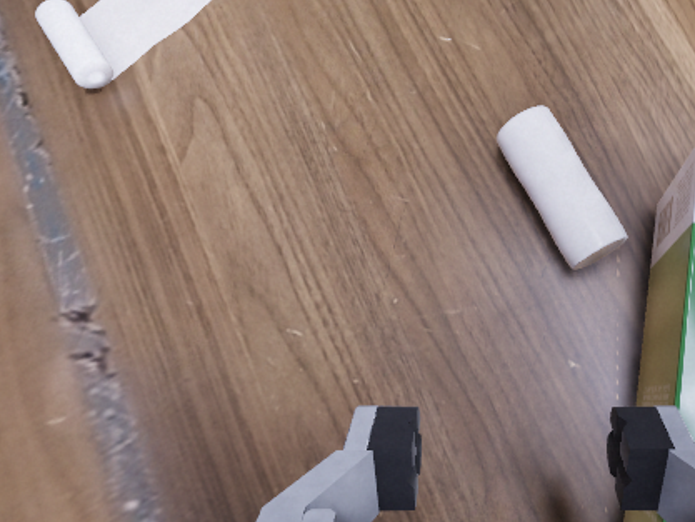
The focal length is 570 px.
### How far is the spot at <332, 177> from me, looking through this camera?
328 mm

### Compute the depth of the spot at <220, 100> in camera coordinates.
361 mm

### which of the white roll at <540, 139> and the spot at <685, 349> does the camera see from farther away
the white roll at <540, 139>

